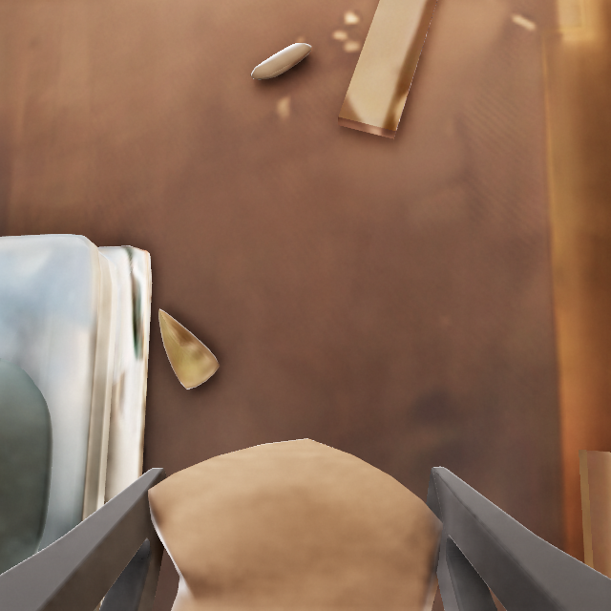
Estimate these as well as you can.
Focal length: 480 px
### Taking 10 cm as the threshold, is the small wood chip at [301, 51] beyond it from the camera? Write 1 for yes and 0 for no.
1

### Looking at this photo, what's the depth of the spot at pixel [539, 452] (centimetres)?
Roughly 19 cm.

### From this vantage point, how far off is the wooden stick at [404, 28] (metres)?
Roughly 0.24 m.

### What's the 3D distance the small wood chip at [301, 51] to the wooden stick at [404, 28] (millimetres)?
Roughly 52 mm.

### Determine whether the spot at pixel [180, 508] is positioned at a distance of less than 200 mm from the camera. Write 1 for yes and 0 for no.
1

